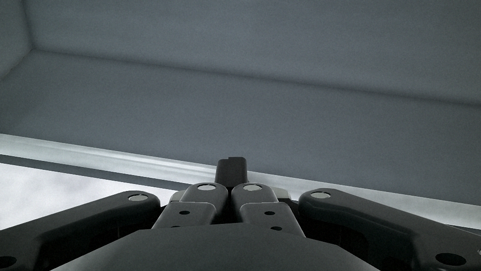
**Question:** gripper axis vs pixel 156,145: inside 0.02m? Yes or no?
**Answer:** no

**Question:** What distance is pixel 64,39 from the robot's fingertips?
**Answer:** 0.157m

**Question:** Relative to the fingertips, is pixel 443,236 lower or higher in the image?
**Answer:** lower

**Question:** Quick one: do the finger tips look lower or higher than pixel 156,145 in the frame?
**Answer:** lower

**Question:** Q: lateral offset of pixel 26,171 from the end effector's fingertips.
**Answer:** 0.082m left

